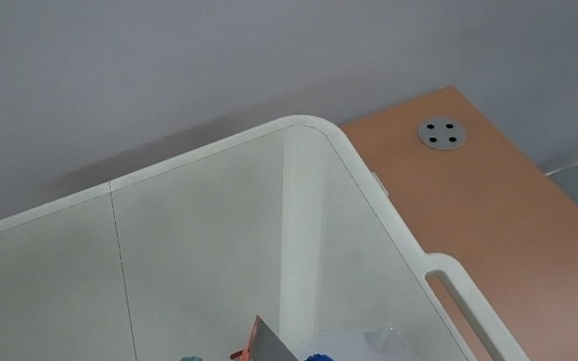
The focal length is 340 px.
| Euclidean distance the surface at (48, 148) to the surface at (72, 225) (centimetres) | 21.6 |
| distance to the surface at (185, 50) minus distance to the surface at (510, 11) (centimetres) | -22.9 |
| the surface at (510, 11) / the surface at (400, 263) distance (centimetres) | 60.5 |
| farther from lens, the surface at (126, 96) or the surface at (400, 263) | surface at (126, 96) |
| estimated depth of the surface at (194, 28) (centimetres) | 46.2 |
